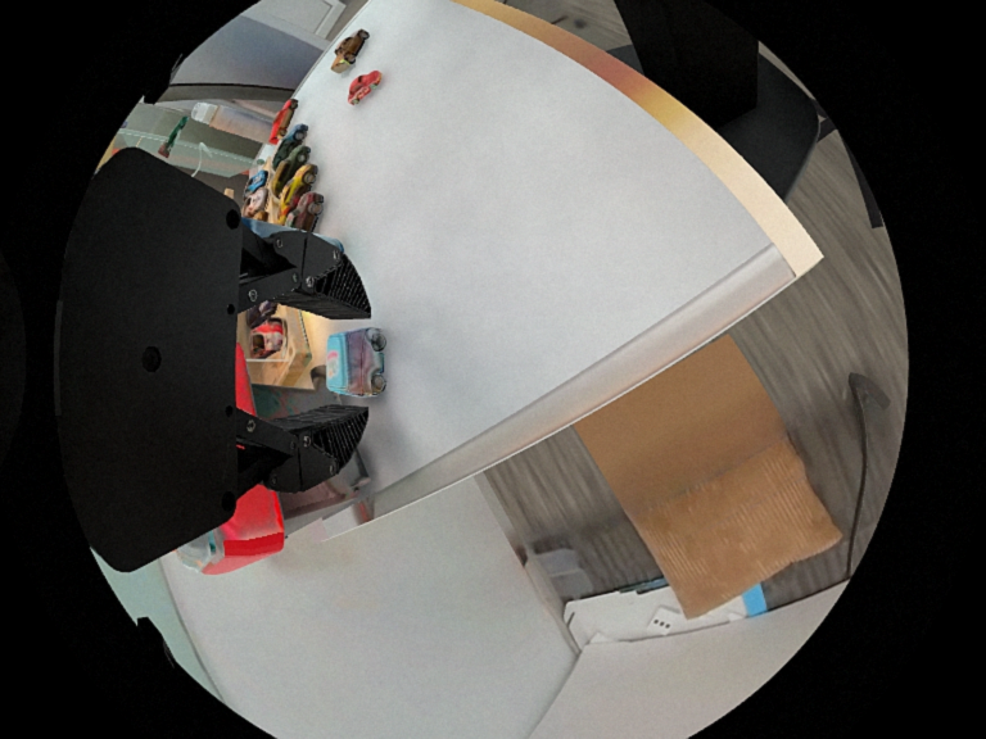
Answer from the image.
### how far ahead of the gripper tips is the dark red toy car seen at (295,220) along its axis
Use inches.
2.1 inches

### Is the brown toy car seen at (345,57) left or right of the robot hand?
left

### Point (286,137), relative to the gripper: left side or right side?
left

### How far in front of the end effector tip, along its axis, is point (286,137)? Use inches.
3.7 inches

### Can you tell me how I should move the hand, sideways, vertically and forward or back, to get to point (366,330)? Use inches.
0.3 inches right; 0.7 inches up; 0.2 inches forward

